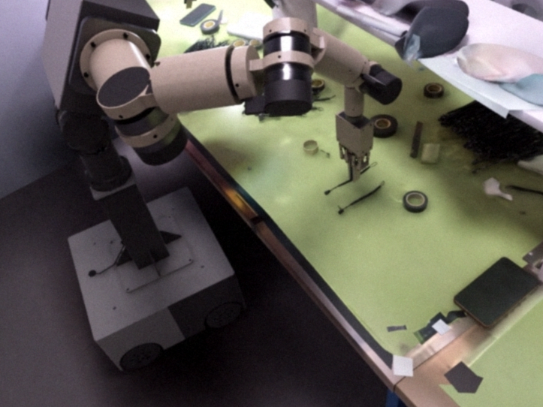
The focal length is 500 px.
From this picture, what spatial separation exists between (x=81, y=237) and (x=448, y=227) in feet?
4.480

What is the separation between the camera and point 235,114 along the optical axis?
1537 millimetres

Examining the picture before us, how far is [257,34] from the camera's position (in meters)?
1.770

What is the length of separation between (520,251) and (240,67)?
2.428 ft

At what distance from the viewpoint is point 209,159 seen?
141.6 cm

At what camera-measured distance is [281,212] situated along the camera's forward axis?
1253 millimetres

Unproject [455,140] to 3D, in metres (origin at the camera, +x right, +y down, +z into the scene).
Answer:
(0.491, -0.170, 1.345)

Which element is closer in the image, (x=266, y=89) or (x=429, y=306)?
(x=266, y=89)

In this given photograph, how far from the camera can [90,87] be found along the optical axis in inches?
43.63

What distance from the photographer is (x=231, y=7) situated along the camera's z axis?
199.0cm

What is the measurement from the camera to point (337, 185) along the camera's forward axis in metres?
1.291

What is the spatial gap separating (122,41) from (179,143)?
0.280m

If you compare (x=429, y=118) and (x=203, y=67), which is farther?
(x=429, y=118)

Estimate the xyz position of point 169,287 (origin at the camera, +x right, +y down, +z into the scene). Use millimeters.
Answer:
(-352, 288, 1707)

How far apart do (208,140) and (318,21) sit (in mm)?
702

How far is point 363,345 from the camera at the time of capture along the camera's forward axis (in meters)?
1.002

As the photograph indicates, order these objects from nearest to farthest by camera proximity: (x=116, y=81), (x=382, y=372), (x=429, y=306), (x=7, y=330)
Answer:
1. (x=116, y=81)
2. (x=382, y=372)
3. (x=429, y=306)
4. (x=7, y=330)
